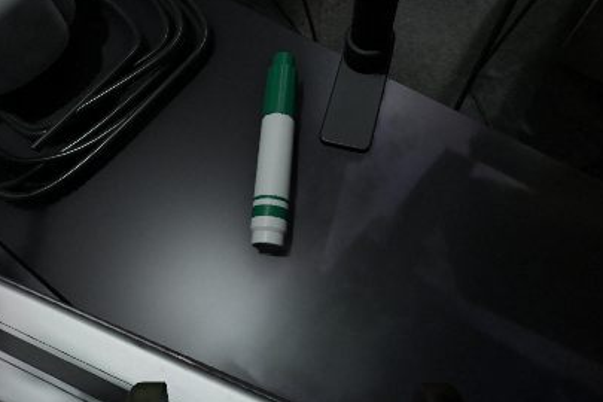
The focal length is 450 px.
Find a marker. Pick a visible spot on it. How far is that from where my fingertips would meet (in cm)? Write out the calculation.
Where the fingertips would meet: at (289, 400), depth: about 9.2 cm
Marker: at (271, 173), depth: about 23.1 cm
Forward = object depth - fingertip depth = 23.1 - 9.2 = 13.9 cm
Right of the fingertips: about 0.2 cm
Down from the fingertips: about -4.1 cm
Distance = sqrt(forward^2 + right^2 + down^2) = sqrt(13.9^2 + 0.2^2 + (-4.1)^2) = 14.5 cm
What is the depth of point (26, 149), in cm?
27.8
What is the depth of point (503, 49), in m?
1.23
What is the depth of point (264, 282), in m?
0.23
